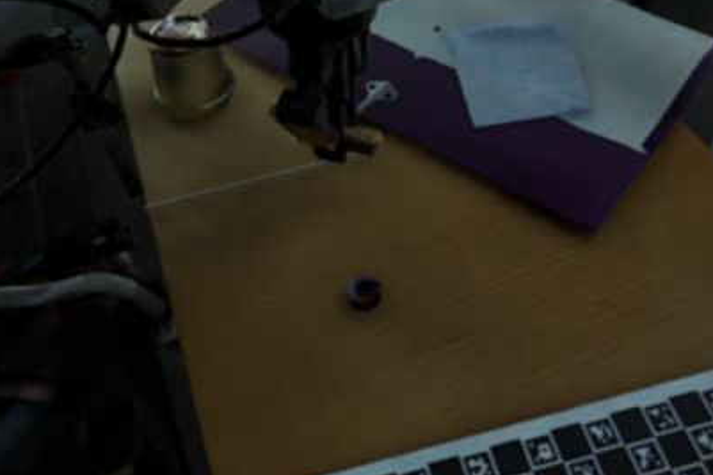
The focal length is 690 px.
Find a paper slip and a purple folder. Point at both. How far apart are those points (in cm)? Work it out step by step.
Paper slip: at (537, 61), depth ~ 65.4 cm
Purple folder: at (575, 166), depth ~ 56.4 cm
Gap in the image plane ~ 10.2 cm
Depth gap = 65.4 - 56.4 = 9.0 cm
Straight-line distance = sqrt(gap in the image plane**2 + depth gap**2) = sqrt(10.2**2 + 9.0**2) = 13.6 cm
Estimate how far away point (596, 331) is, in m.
0.480
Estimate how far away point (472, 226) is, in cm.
54.4
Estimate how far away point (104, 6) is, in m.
0.366
